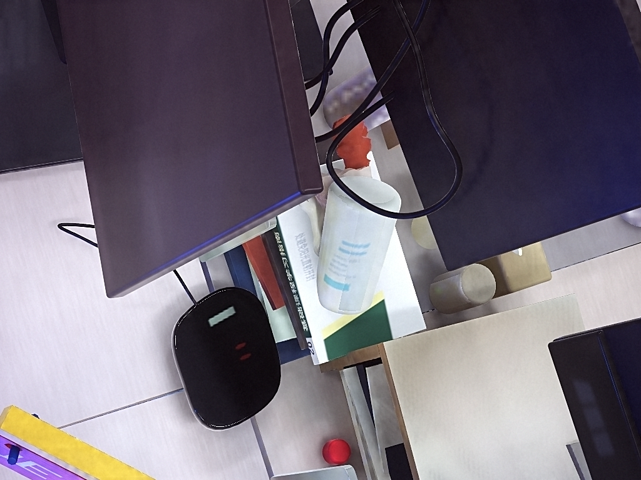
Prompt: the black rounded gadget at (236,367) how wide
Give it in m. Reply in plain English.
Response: I'd estimate 0.09 m.

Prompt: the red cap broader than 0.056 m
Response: no

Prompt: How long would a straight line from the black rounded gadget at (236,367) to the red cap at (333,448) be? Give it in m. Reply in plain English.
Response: About 0.12 m apart.

